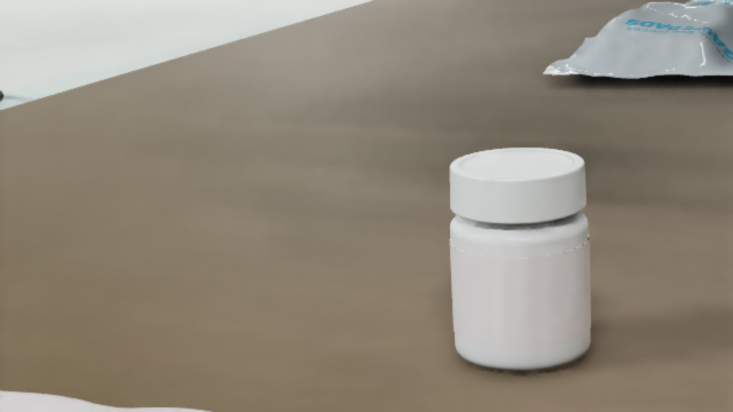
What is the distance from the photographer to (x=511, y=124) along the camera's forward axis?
2.111ft

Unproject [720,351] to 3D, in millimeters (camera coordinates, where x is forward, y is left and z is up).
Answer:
(380, -86, -36)

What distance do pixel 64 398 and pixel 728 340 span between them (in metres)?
0.170

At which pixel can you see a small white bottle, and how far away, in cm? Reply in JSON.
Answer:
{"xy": [543, 310], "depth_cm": 36.9}

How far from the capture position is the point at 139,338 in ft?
1.367

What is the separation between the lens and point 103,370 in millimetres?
395

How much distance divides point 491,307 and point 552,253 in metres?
0.019

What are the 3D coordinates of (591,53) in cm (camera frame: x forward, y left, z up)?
(71.6, -10.3, 7.0)

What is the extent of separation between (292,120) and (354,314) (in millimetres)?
264

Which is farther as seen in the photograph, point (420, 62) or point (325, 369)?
point (420, 62)

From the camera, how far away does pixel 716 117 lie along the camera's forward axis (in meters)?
0.631

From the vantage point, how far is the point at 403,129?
646mm

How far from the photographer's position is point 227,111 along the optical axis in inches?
27.84

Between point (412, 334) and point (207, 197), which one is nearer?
point (412, 334)

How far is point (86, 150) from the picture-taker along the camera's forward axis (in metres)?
0.647

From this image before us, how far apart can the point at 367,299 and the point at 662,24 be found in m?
0.337

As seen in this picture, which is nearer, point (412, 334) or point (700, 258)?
point (412, 334)

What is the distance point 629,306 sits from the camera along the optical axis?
0.416 metres
